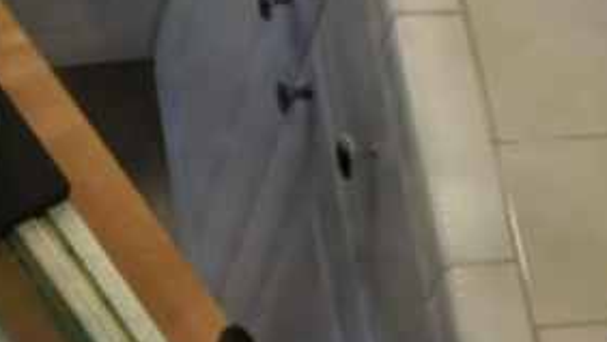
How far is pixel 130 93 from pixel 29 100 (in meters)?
0.927

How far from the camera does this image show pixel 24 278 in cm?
131.7

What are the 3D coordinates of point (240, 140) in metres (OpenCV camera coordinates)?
(-0.050, -0.024, 1.812)

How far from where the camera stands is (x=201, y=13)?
6.366 ft

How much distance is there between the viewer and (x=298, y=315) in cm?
164.8

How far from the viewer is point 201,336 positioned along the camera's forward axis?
52.25 inches

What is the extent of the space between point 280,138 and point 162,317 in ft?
1.195

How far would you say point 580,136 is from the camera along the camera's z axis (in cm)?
128.8

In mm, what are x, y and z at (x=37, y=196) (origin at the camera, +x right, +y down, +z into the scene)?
(-148, 14, 1287)

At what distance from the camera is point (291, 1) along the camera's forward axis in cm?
159.8

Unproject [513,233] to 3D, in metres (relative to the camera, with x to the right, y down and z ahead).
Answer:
(0.114, 0.034, 1.252)

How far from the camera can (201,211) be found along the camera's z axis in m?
2.002

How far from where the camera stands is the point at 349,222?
1.492 meters

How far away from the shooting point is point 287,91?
61.10 inches
